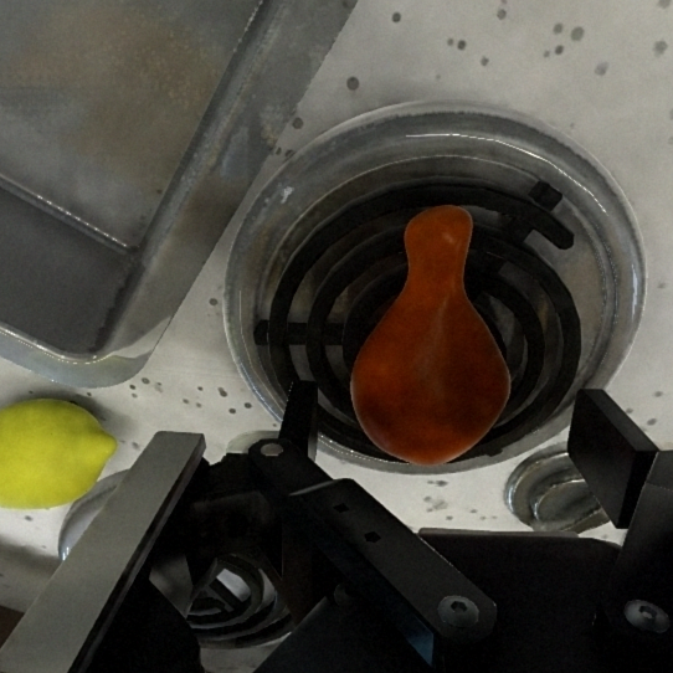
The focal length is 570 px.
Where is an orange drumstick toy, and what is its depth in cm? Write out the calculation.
Position in the image: (446, 350)
Edges: (357, 355), (485, 323)
Size in the image = sqrt((485 - 357)^2 + (355 - 323)^2) = 132 px
Physical size: about 3.6 cm
Depth = focal length * physical size / size in the image = 570 * 3.6 / 132 = 15.5 cm
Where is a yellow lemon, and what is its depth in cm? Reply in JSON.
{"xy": [35, 445], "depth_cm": 18.7}
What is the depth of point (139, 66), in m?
0.21
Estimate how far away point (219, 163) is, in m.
0.16
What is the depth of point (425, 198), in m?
0.15
